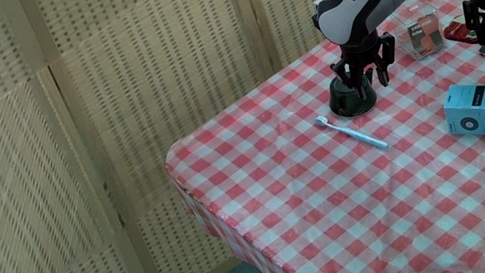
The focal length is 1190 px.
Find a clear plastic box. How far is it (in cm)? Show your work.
Position in the image: (427, 41)
Edge pixels: (396, 39), (441, 25)
Span in pixels = sqrt((441 - 396)^2 + (39 - 25)^2) = 47 px
Real span: about 10.7 cm
Depth = focal length * real span / span in pixels = 1190 * 10.7 / 47 = 270.9 cm
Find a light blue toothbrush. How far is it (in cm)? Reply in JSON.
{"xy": [320, 121], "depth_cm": 244.8}
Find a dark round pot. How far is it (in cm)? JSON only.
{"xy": [348, 107], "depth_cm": 243.8}
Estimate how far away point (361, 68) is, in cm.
222.9
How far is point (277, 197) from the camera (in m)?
2.329
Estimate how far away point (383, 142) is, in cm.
234.4
